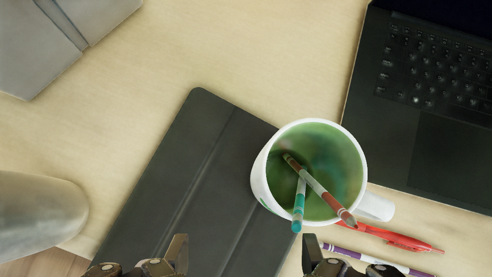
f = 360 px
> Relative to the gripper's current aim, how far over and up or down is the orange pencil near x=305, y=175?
right by 58 millimeters and up by 14 millimeters
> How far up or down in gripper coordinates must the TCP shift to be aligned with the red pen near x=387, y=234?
down by 74 millimeters
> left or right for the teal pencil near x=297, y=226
right
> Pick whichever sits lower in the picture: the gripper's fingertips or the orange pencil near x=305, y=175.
the gripper's fingertips
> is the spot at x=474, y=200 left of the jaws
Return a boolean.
false
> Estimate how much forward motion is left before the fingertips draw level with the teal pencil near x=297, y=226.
around 37 millimeters
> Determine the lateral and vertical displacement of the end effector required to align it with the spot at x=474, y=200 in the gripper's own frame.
right by 284 millimeters and down by 37 millimeters
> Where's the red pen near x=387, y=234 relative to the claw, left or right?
right
